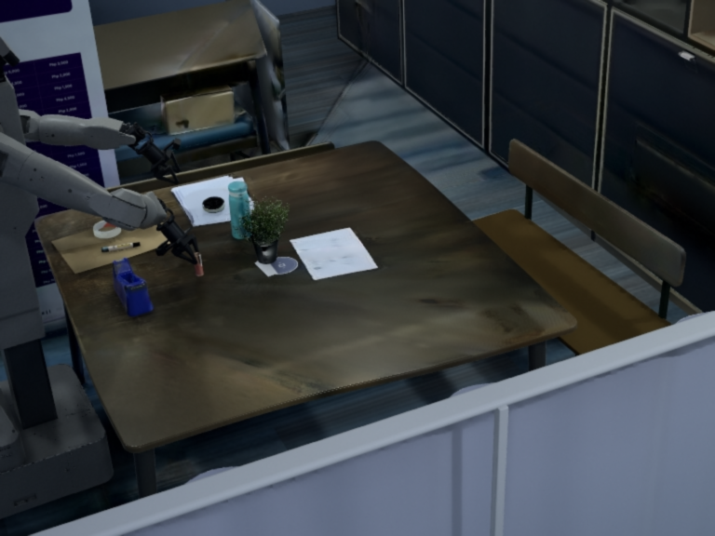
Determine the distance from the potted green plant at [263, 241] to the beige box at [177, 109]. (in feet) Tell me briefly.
Straight line: 5.8 feet.

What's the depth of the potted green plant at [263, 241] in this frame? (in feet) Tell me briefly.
12.6 feet.

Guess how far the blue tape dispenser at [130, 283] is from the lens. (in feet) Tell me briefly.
Its depth is about 12.5 feet.

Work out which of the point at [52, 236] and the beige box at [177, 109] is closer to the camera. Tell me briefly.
I'd say the point at [52, 236].

